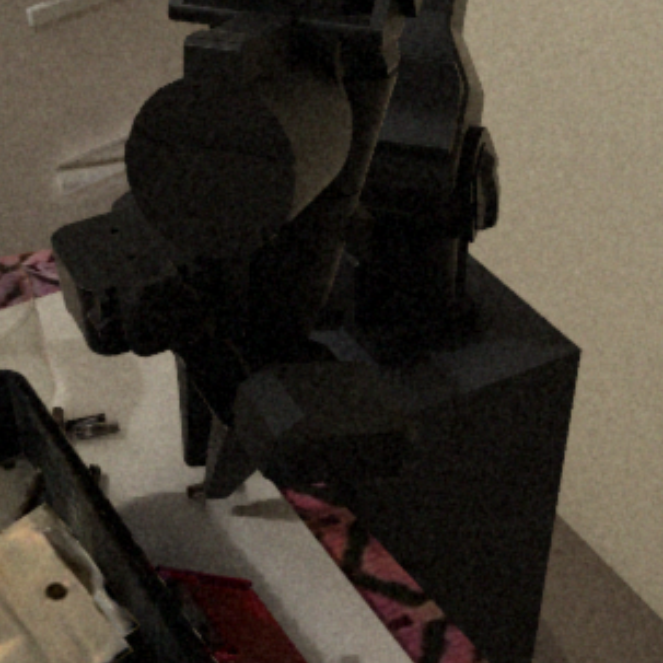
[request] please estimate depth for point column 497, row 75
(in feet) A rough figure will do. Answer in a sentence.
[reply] The camera's distance to point column 497, row 75 comes out to 5 ft.
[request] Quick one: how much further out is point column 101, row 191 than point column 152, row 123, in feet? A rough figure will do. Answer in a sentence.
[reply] The depth offset of point column 101, row 191 relative to point column 152, row 123 is 4 ft.
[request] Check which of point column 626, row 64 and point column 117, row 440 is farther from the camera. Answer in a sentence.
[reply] Between point column 626, row 64 and point column 117, row 440, the greater distance from the camera belongs to point column 626, row 64.
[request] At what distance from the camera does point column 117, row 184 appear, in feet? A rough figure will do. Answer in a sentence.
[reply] The camera's distance to point column 117, row 184 comes out to 5 ft.
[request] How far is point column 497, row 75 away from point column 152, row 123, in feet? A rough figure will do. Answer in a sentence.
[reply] The distance separating point column 497, row 75 and point column 152, row 123 is roughly 3 ft.
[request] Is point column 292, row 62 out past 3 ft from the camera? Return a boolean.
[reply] False
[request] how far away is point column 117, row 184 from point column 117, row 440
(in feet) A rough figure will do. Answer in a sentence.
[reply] The distance of point column 117, row 440 from point column 117, row 184 is about 3 ft.
